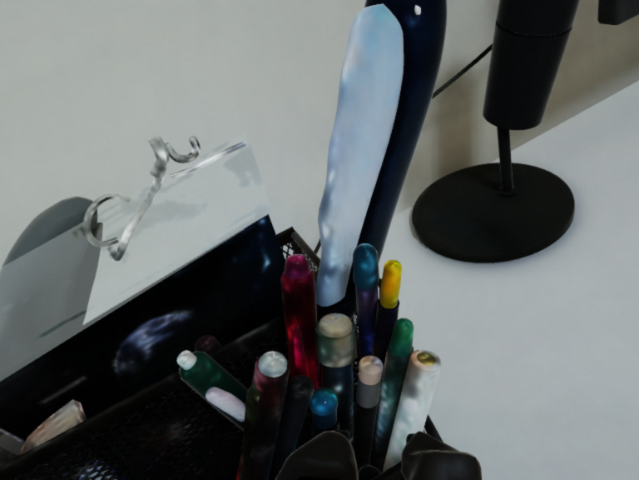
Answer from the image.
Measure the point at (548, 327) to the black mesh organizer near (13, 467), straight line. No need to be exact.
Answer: 0.26 m.
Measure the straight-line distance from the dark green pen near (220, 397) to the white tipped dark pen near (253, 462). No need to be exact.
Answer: 0.03 m.
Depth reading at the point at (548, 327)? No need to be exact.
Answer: 0.28 m.
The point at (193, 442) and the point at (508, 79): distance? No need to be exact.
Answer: 0.27 m.
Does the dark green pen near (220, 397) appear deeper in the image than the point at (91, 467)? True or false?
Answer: False.
